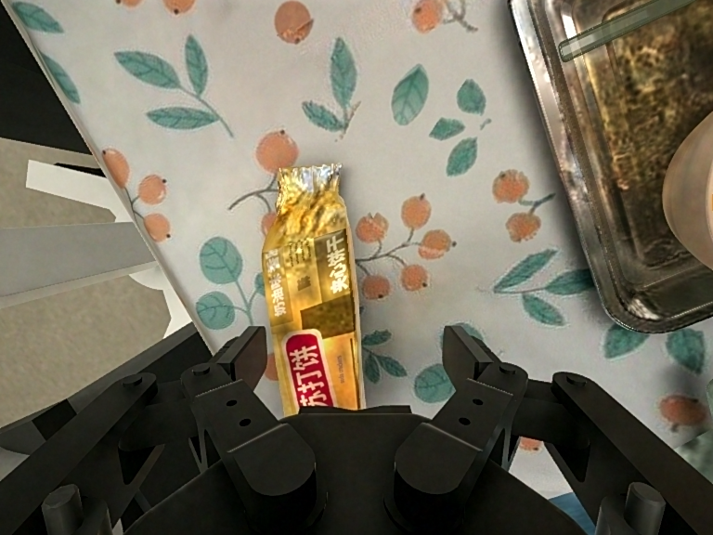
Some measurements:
Q: Estimate how far from the lens the surface at (593, 202) is. Roughly is fine.
A: 19 cm
Q: How far off is the surface at (246, 339) from whoever took this picture? Roughly is fine.
A: 12 cm
Q: how far away is the surface at (585, 108) from the camera in this shot
Roughly is fine.
A: 19 cm
Q: Quick one: the surface at (360, 240) nearer the lens than the gold biscuit package at (310, 336)? Reply YES or NO.
A: NO
Q: Determine whether the surface at (624, 189) is positioned farther from the camera than the surface at (363, 437). Reply YES or NO.
A: YES
Q: Compute the depth of the surface at (576, 222) in camera coordinates. Roughly is fine.
A: 19 cm
